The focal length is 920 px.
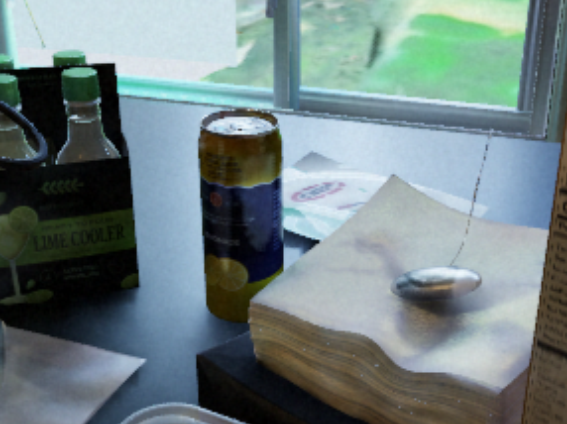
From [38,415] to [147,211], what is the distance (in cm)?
30.7

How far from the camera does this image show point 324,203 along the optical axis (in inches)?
32.21

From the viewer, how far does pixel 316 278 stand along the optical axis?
1.783 feet

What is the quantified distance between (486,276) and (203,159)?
0.202 m

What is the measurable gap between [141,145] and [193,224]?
0.211 m

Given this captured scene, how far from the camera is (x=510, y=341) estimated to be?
46.6cm

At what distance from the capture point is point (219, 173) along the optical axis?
0.607 metres

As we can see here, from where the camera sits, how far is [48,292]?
2.236 ft

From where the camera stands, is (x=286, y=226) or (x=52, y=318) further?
(x=286, y=226)

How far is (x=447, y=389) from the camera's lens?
45.3 cm

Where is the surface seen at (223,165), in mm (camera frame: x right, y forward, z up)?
(-40, 603, 30)

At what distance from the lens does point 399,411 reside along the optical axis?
0.482 metres

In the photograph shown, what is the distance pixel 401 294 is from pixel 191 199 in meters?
0.383

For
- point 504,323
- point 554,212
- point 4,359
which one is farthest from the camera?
point 4,359

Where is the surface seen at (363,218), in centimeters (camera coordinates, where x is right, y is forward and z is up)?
(5.2, 59.6, -0.5)

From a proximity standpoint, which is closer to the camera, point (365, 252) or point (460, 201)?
point (365, 252)

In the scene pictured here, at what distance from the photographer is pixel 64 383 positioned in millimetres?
589
